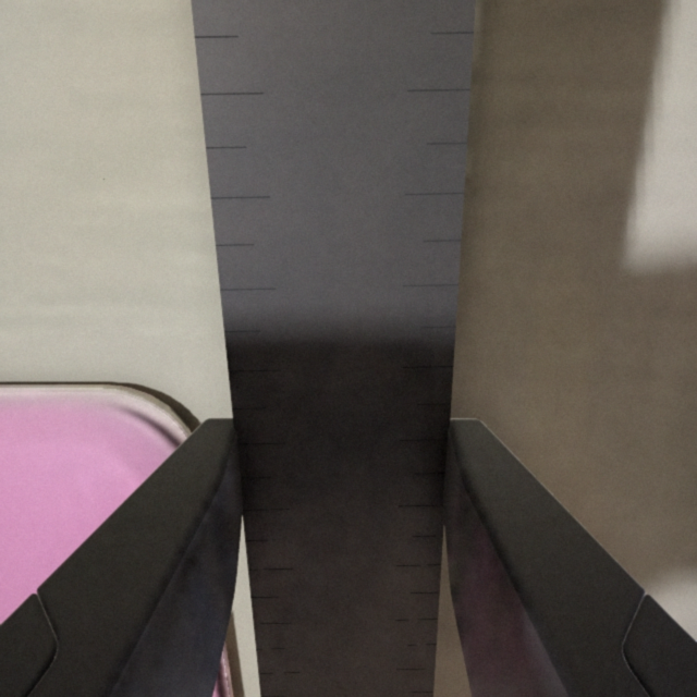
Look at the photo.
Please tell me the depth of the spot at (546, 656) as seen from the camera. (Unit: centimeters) 6.1 cm.
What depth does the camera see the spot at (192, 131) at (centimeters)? 11.0 cm.
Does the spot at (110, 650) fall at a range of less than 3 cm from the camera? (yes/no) No.
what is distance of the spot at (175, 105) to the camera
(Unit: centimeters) 10.8 cm.
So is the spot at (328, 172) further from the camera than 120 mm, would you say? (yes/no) No.
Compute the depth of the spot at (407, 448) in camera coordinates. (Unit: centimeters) 9.6 cm.
